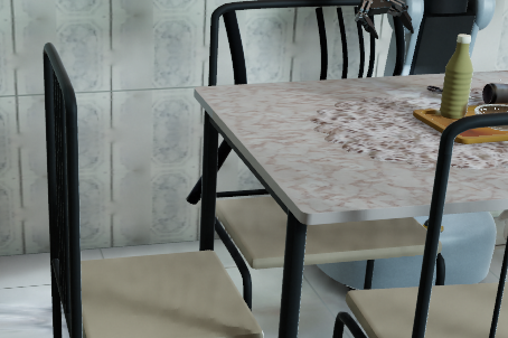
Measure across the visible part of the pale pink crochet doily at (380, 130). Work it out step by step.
True size ≈ 26.3 cm
Opposite edges: (314, 130), (436, 130)
Size in the image = 436 - 314 = 122 px
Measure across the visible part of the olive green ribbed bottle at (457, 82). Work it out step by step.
True size ≈ 16.7 cm
Opposite edges: (452, 119), (463, 43)
Size in the image = √((463 - 452)² + (119 - 43)²) = 77 px
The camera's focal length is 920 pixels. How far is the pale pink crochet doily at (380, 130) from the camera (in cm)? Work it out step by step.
Depth = focal length × true size / size in the image = 920 × 26.3 / 122 = 198.3 cm
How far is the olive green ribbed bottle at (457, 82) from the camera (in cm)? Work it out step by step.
Depth = focal length × true size / size in the image = 920 × 16.7 / 77 = 199.5 cm
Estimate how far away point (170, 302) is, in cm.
196.6
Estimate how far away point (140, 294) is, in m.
1.996
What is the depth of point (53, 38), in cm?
286.0
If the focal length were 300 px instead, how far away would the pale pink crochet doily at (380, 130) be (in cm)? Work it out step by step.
Depth = focal length × true size / size in the image = 300 × 26.3 / 122 = 64.7 cm
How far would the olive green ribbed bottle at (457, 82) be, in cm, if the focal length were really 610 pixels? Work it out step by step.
Depth = focal length × true size / size in the image = 610 × 16.7 / 77 = 132.3 cm
